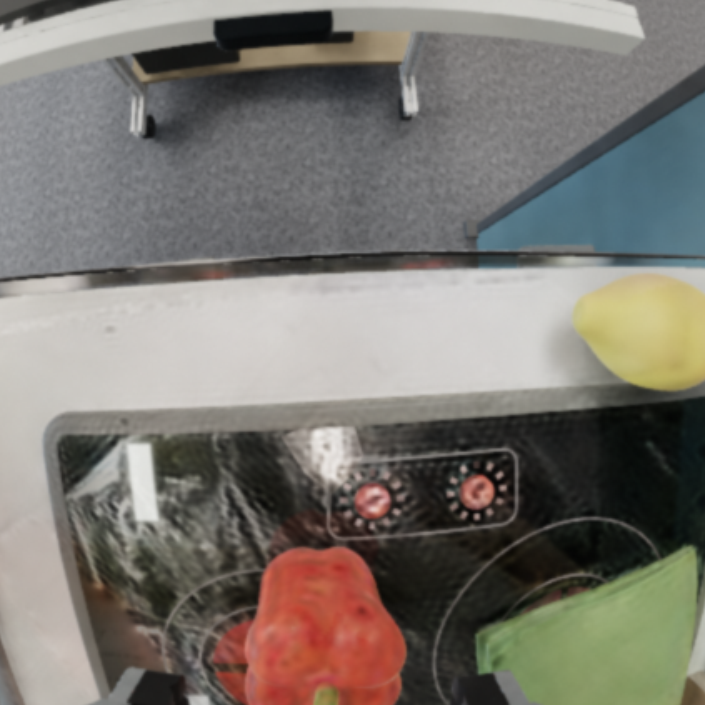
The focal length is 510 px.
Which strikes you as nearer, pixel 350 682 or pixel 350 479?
pixel 350 682

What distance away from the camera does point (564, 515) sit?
17.1 centimetres

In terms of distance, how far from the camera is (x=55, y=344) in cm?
16.3

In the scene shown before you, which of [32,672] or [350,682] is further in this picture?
[32,672]

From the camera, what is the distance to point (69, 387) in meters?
0.164

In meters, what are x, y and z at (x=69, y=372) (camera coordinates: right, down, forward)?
(-0.103, 0.008, 0.164)

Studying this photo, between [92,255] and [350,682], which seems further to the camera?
[92,255]

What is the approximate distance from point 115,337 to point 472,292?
0.125m

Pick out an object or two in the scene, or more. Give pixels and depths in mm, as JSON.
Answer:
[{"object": "red bell pepper", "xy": [300, 635], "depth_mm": 118}, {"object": "yellow produce", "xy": [642, 319], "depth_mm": 138}]

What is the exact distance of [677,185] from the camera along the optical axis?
29.9cm

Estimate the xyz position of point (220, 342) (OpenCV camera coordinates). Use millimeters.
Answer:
(-44, -3, 166)

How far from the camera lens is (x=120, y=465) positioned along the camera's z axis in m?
0.162

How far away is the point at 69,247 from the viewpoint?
77.6 cm

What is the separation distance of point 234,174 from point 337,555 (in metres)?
0.753

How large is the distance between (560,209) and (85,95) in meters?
0.832

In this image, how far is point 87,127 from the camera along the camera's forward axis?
2.519 feet

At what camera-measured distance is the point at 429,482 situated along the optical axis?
0.168m
